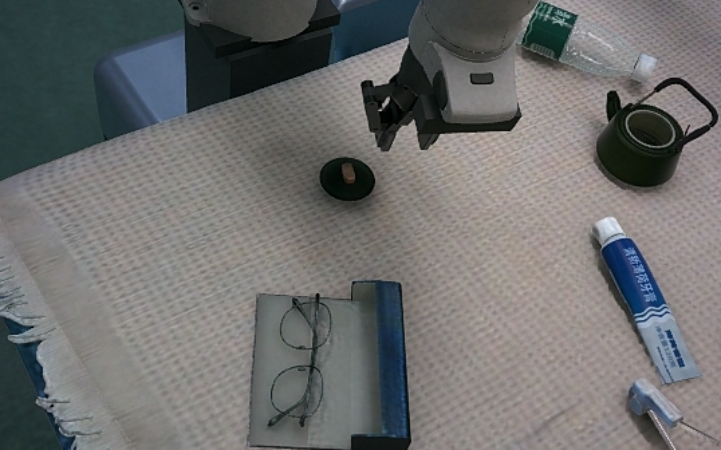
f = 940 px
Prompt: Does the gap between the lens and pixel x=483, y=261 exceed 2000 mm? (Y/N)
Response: N.

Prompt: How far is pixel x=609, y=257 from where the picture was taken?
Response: 999 mm.

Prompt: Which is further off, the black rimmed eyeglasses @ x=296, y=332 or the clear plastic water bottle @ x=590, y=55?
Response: The clear plastic water bottle.

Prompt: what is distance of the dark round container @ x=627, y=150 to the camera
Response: 1063 mm.

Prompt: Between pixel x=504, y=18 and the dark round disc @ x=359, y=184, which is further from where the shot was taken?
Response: The dark round disc @ x=359, y=184.

